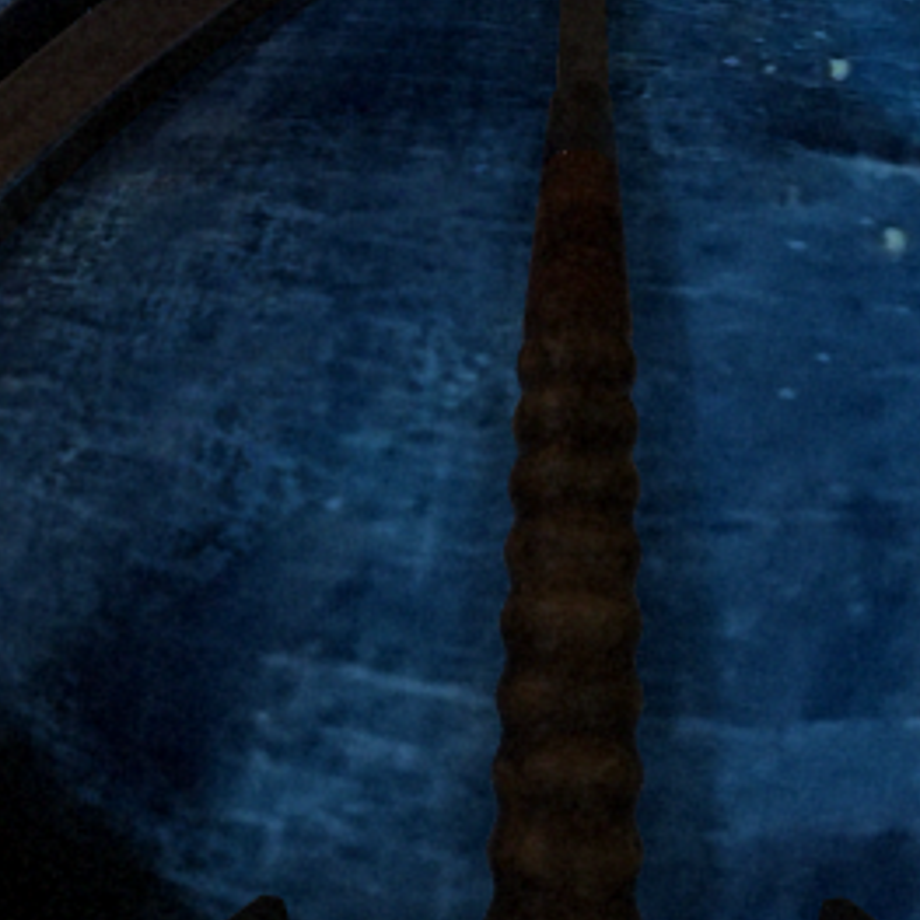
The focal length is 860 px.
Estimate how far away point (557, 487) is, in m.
0.202
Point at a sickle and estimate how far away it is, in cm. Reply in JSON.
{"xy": [582, 841], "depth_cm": 15.4}
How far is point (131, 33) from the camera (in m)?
0.333
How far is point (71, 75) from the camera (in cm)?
31.7
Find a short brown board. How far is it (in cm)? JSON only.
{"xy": [159, 22], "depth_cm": 33.7}
